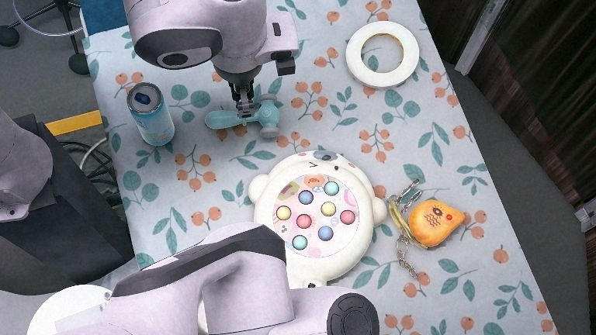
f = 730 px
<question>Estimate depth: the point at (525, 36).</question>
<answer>1.75 meters.</answer>
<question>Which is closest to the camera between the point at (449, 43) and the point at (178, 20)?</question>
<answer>The point at (178, 20).</answer>
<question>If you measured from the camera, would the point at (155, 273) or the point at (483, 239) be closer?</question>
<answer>The point at (155, 273).</answer>
